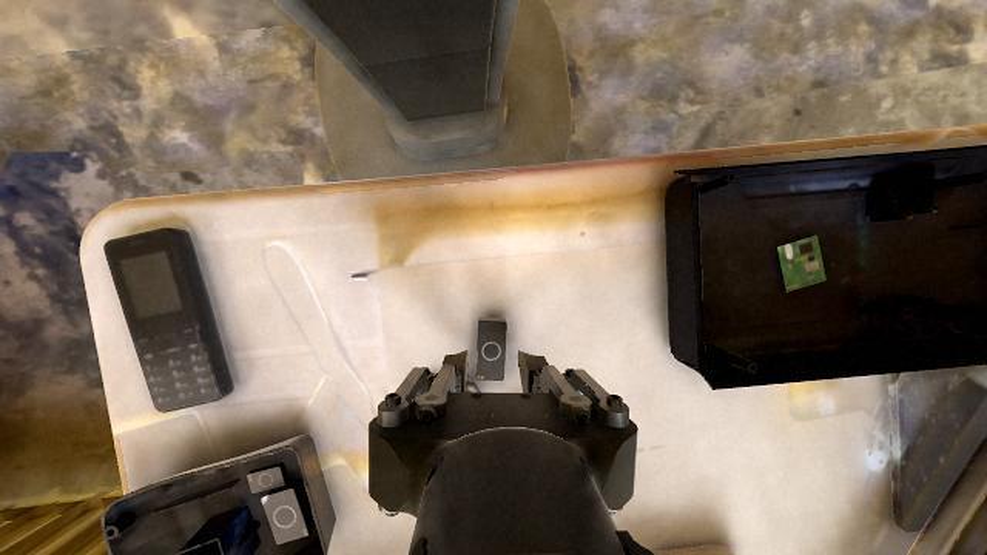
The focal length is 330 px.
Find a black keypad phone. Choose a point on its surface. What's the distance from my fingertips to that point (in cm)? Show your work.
Where the fingertips would meet: pixel (492, 354), depth ≈ 23.2 cm
Black keypad phone: pixel (176, 363), depth ≈ 22.2 cm
Ahead = object depth - fingertip depth = 22.2 - 23.2 = -1.0 cm
Right of the fingertips ≈ -21.0 cm
Down from the fingertips ≈ 0.4 cm
Distance = √(ahead² + right² + down²) = √((-1.0)² + (-21.0)² + 0.4²) = 21.0 cm
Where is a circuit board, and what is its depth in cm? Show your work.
Position in the image: (802, 255)
Edges: (795, 240), (806, 286)
Apparent size = √((806 - 795)² + (286 - 240)²) = 47 px
Physical size ≈ 3.4 cm
Distance from the camera = focal length · physical size / apparent size = 330 · 3.4 / 47 = 23.9 cm
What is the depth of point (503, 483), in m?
0.068
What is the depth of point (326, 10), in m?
0.261
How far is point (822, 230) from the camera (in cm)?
23.9
